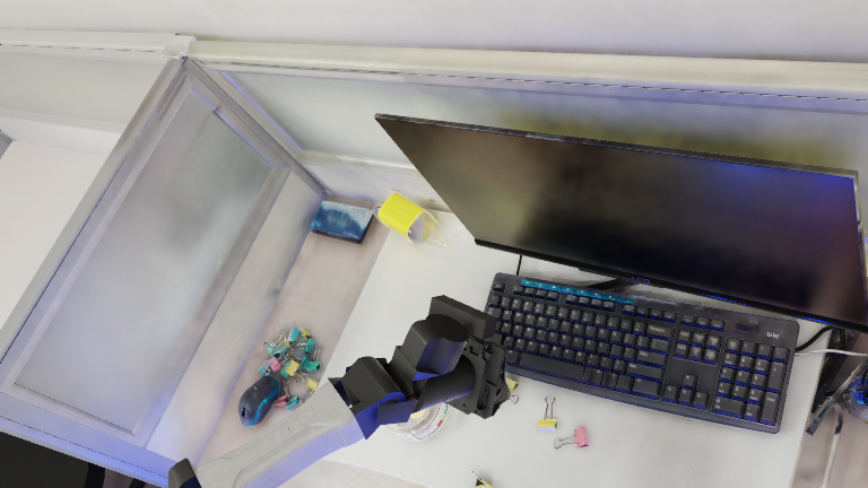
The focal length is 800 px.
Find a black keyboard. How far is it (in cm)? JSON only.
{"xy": [643, 356], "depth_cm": 107.8}
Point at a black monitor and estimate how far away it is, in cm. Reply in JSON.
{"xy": [537, 206], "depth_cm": 100.7}
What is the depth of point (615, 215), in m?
0.932
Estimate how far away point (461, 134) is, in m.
0.923
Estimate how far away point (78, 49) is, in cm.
146.7
